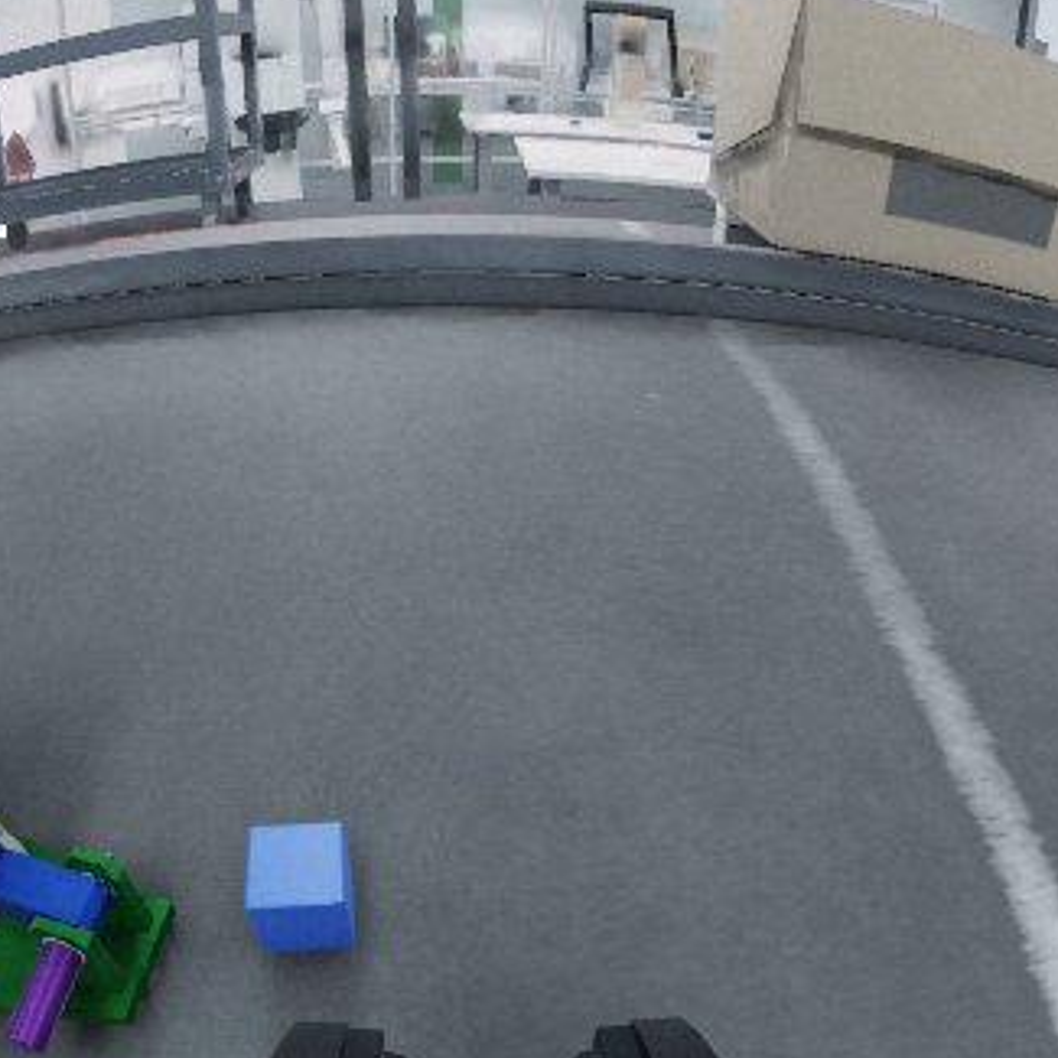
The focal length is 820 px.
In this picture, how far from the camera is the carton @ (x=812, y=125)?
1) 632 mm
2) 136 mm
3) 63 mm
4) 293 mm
1) 632 mm
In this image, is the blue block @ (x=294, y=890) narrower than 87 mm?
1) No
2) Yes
2) Yes
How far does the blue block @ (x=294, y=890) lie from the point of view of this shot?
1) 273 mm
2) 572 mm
1) 273 mm
